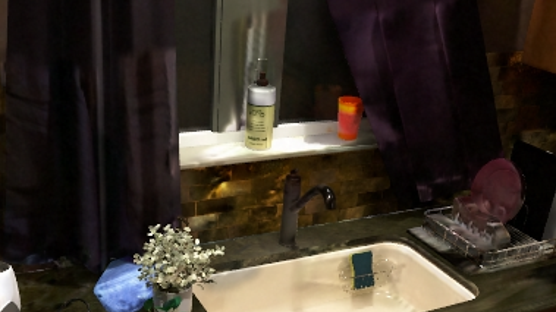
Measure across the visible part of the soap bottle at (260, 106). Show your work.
Actual size ≈ 22.5 cm
Endpoints: (258, 150), (262, 71)
Size in the image = √((262 - 258)² + (150 - 71)²) = 79 px
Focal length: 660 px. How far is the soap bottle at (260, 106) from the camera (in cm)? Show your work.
Distance from the camera = focal length × actual size / size in the image = 660 × 22.5 / 79 = 188.0 cm
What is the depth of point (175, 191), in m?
1.777
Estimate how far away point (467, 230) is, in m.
2.044
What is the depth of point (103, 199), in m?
1.700
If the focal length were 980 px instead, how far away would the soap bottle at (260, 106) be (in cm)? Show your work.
Distance from the camera = focal length × actual size / size in the image = 980 × 22.5 / 79 = 279.1 cm
